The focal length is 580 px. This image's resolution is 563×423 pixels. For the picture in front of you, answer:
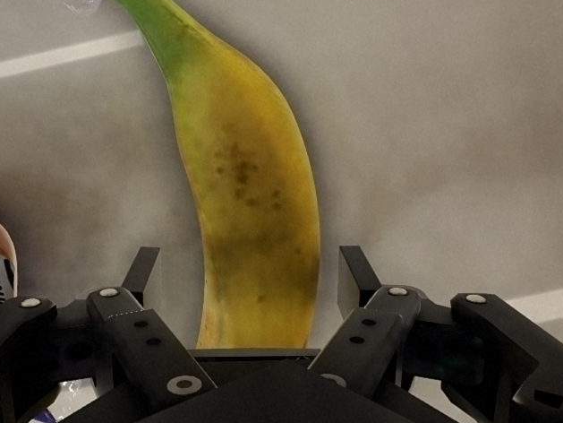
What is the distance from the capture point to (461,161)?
0.701ft

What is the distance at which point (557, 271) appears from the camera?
22.8 cm

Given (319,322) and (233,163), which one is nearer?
(233,163)

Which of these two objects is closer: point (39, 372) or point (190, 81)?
point (39, 372)

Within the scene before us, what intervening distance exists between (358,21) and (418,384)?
0.141 meters

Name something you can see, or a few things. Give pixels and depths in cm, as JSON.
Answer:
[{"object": "yellow banana", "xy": [241, 188], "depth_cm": 17.3}]

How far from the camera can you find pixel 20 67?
0.193 meters

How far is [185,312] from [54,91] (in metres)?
0.093

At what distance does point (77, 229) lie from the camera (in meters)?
0.209

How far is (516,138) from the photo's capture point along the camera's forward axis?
0.213m

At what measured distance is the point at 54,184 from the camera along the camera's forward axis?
204 millimetres

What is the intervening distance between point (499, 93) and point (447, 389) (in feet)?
0.351

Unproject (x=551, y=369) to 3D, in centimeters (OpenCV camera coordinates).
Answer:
(5.3, 3.1, 11.9)

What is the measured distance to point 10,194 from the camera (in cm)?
20.4

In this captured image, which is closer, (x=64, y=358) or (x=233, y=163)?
(x=64, y=358)

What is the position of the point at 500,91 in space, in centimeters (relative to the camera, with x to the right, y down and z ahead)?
(7.6, -4.2, 20.8)

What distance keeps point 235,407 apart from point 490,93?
17.4 centimetres

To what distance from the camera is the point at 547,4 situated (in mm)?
201
